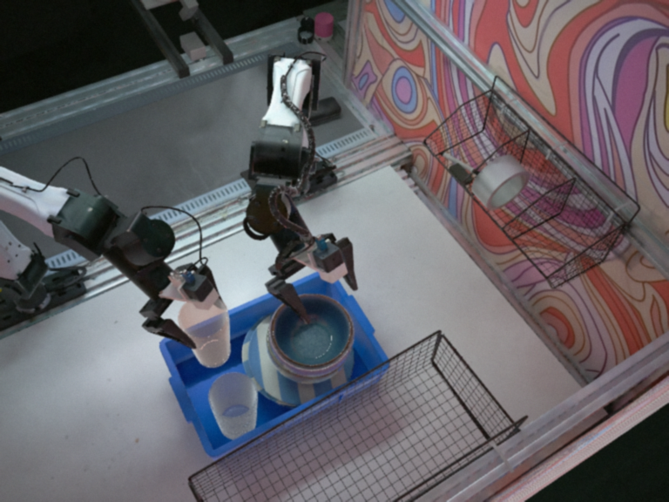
[request] Give the depth of the greyish purple bowl at pixel [299, 369] relative to the camera. Roughly is fine.
[reply] Roughly 1.1 m from the viewpoint.
[request] How far from the camera would you say the black wire basket at pixel [491, 443] is? Roughly is fine.
[reply] About 0.7 m.
[request] Looking at this photo, would you say the surface at [438, 301] is nearer to the camera than the surface at [286, 459]? (Y/N)
[reply] N
[request] Find the distance between the surface at [432, 252] and the whitish hollow cylinder at pixel [495, 196]. Roughly is fine.
[reply] About 0.3 m.
[request] How far are the black wire basket at pixel [491, 443] and the greyish purple bowl at pixel [299, 369] from each other? Roughly is fine.
[reply] Just about 0.4 m.
[request] How far do you reckon the surface at [286, 459] is from the surface at [516, 357]? Roughly is fine.
[reply] Roughly 0.5 m.
[request] delta depth the surface at [66, 182] vs the whitish hollow cylinder at pixel [495, 196]? Roughly is fine.
[reply] About 0.3 m.
